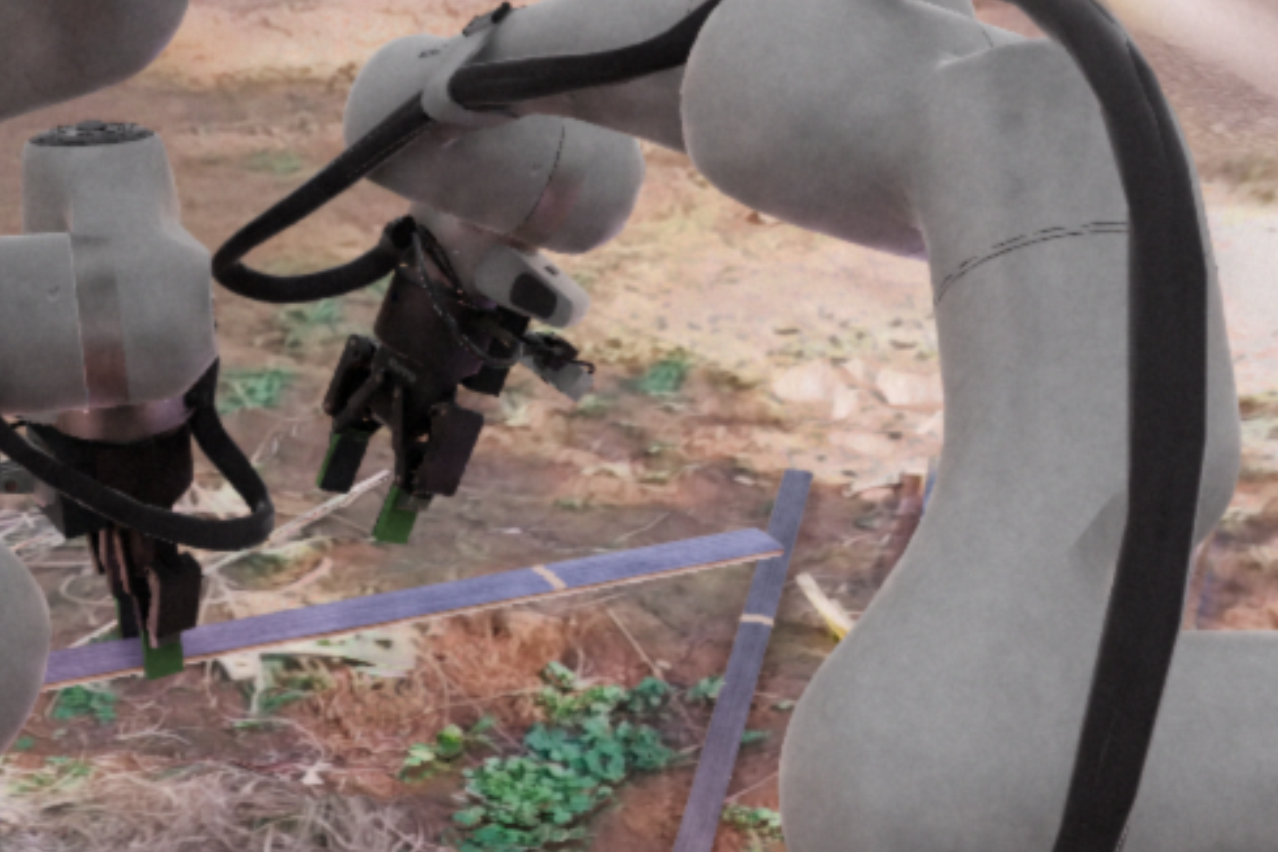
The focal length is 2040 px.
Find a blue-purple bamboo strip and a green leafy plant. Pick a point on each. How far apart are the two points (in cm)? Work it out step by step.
Blue-purple bamboo strip: at (231, 641), depth ~ 133.5 cm
Green leafy plant: at (591, 772), depth ~ 147.8 cm
Gap in the image plane ~ 24.9 cm
Depth gap = 147.8 - 133.5 = 14.3 cm
Total distance = sqrt(gap in the image plane**2 + depth gap**2) = sqrt(24.9**2 + 14.3**2) = 28.7 cm
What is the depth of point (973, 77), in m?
0.797
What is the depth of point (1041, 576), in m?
0.686
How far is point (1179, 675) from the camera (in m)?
0.685
